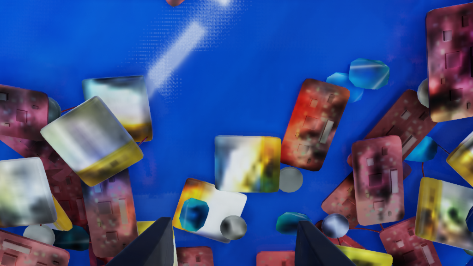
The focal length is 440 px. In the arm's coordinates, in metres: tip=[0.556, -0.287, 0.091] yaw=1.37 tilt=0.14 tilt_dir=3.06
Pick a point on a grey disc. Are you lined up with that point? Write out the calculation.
Grey disc: at (291, 184)
Where the gripper would land: (238, 168)
Gap right in the image ~ 0.020 m
Gap up in the image ~ -0.006 m
Image right, in the arm's axes = (cos(yaw), sin(yaw)) = (cos(1.37), sin(1.37)) = (0.199, 0.980)
Image up, in the arm's axes = (-sin(yaw), cos(yaw)) = (-0.980, 0.199)
Move = gap right * image right + gap up * image up = 0.020 * (0.199, 0.980) + (-0.006) * (-0.980, 0.199) = (0.010, 0.018) m
Target = tip + move = (0.556, -0.287) + (0.010, 0.018) = (0.566, -0.269) m
Distance to move = sqrt(0.010**2 + 0.018**2) = 0.021 m
Lined up (within 0.02 m)? 0.021 >= 0.02, so no
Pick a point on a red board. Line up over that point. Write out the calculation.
Red board: at (299, 136)
Where the gripper would land: (238, 168)
Gap right in the image ~ 0.021 m
Gap up in the image ~ 0.011 m
Image right, in the arm's axes = (cos(yaw), sin(yaw)) = (cos(1.37), sin(1.37)) = (0.199, 0.980)
Image up, in the arm's axes = (-sin(yaw), cos(yaw)) = (-0.980, 0.199)
Move = gap right * image right + gap up * image up = 0.021 * (0.199, 0.980) + 0.011 * (-0.980, 0.199) = (-0.007, 0.023) m
Target = tip + move = (0.556, -0.287) + (-0.007, 0.023) = (0.549, -0.264) m
Distance to move = sqrt((-0.007)**2 + 0.023**2) = 0.024 m
Lined up to begin with (within 0.02 m)? 0.024 >= 0.02, so no
